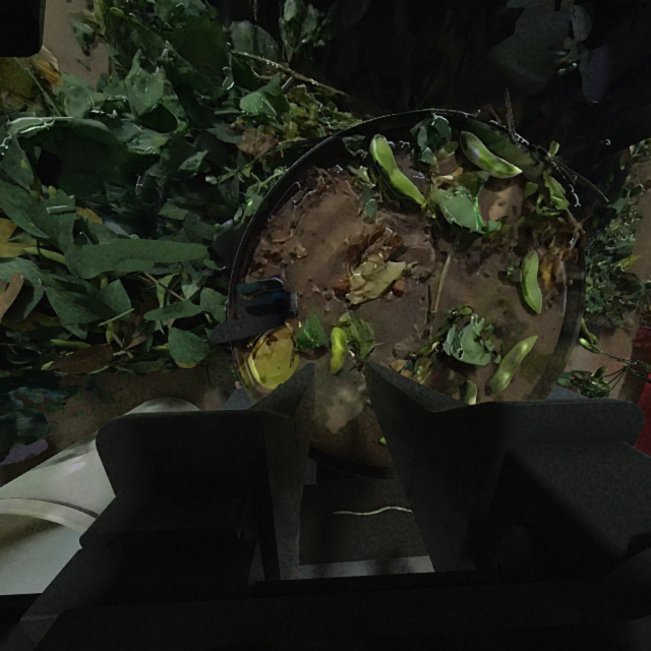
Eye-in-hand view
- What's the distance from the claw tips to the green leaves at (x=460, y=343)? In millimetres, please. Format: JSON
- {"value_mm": 101}
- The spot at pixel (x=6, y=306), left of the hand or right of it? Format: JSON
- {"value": "left"}
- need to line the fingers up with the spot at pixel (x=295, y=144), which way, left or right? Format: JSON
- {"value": "left"}
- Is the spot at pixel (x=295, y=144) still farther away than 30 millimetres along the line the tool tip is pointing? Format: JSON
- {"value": true}
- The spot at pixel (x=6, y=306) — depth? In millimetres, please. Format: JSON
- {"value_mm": 211}
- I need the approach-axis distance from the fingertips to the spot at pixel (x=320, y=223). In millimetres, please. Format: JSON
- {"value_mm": 55}
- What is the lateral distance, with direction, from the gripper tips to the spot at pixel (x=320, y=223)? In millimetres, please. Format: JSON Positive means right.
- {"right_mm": -9}
